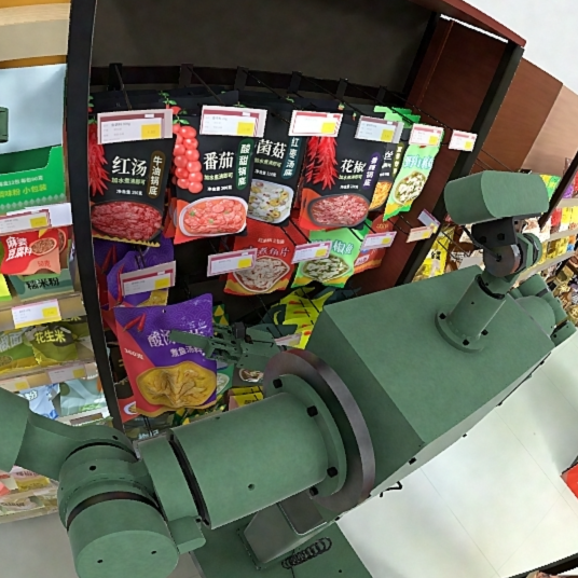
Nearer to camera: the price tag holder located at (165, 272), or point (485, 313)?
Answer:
Point (485, 313)
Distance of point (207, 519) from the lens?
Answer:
~33.6 cm
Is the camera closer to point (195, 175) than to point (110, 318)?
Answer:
Yes
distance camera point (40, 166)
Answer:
~55.1 cm
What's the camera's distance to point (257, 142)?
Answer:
~63.7 cm
